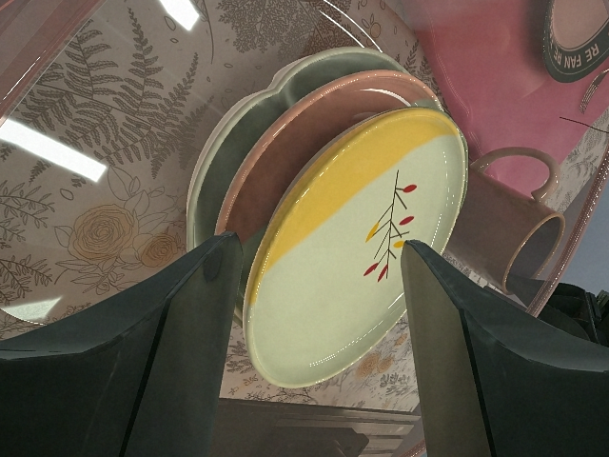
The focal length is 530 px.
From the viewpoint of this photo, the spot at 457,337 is 9 cm away.
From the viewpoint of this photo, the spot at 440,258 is 12 cm away.
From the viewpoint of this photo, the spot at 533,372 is 6 cm away.
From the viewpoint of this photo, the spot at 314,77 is 35 cm away.
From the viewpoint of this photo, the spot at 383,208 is 36 cm away.
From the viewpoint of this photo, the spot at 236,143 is 34 cm away.
